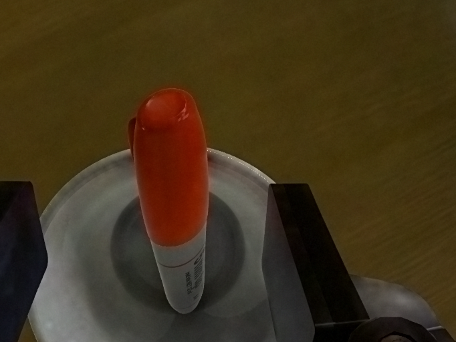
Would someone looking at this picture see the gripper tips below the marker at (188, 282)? no
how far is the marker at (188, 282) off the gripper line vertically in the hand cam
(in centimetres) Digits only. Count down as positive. 6.1
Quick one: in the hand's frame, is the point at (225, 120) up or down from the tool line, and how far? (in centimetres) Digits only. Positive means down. 2.7
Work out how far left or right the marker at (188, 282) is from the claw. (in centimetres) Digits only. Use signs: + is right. 0.7
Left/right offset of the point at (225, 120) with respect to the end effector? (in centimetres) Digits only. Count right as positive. 2.6
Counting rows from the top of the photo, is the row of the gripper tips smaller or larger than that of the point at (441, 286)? smaller
